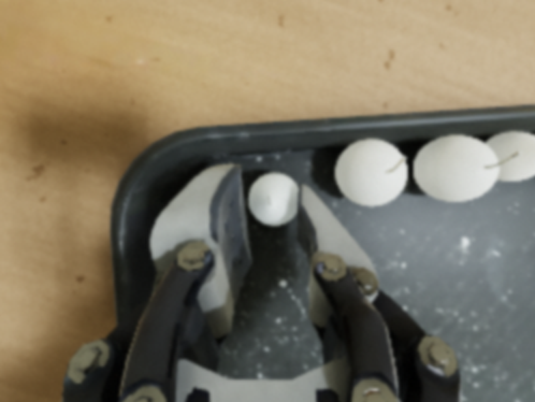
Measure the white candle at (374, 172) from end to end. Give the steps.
Physical size ≈ 3.1 cm
Edge pixels: (335, 172), (407, 172)
Apparent size = 407 − 335 = 72 px
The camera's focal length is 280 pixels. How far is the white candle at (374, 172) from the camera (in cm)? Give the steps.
Depth = focal length × physical size ÷ apparent size = 280 × 3.1 ÷ 72 = 12.1 cm
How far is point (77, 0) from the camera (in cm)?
15.4
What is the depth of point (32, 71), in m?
0.154
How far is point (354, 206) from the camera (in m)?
0.152
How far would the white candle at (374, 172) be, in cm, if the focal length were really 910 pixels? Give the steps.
Depth = focal length × physical size ÷ apparent size = 910 × 3.1 ÷ 72 = 39.2 cm
